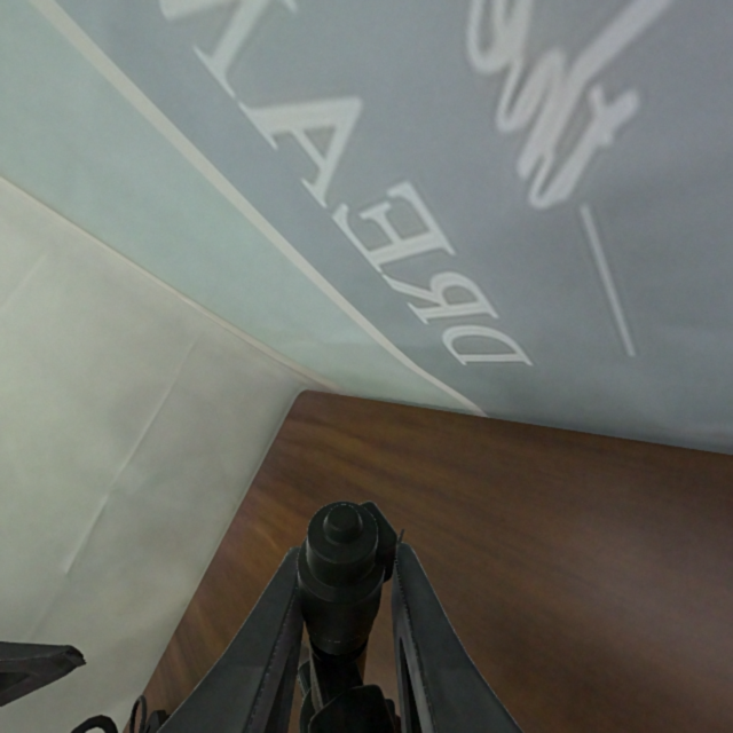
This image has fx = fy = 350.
What's the z-distance of the black mini tripod at <332, 603> from the camera? Reply in plain English.
About 2.6 inches.
Which one is deeper in the image, the surface at <612, 723> or the surface at <485, 619>? Reply in plain English.
The surface at <485, 619> is the farther one.
Please compute the straight-line distance between the surface at <556, 632> and the surface at <514, 441>. Reply in plain English.
Around 5.1 inches.
